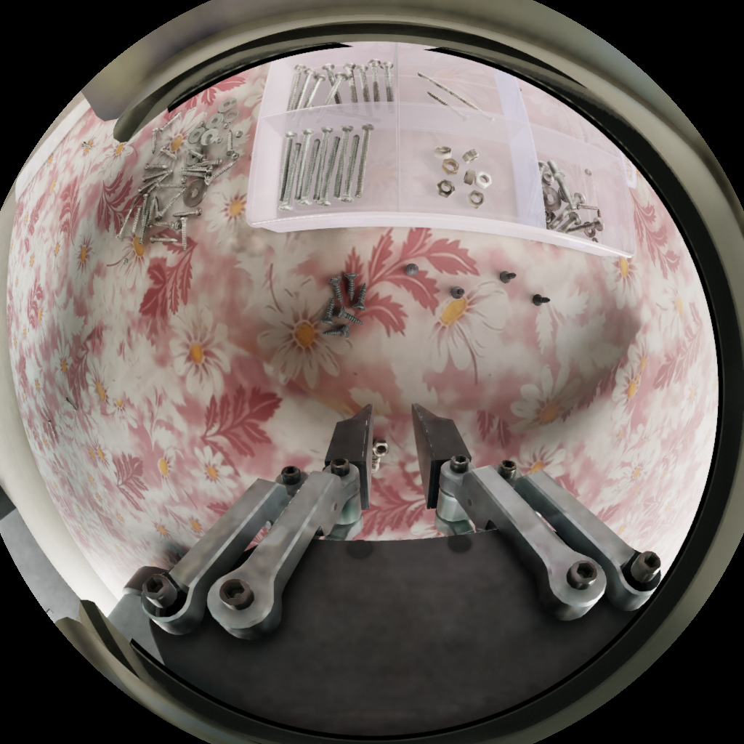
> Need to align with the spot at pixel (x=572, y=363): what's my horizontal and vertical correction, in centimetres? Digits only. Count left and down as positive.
(-13.5, -1.5)
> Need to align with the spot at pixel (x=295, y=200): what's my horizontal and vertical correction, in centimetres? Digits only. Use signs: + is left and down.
(6.0, -11.7)
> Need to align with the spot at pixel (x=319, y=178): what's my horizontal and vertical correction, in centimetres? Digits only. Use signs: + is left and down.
(4.4, -13.1)
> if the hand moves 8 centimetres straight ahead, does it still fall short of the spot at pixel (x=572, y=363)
no
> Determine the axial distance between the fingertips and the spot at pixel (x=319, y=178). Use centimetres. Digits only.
4.0
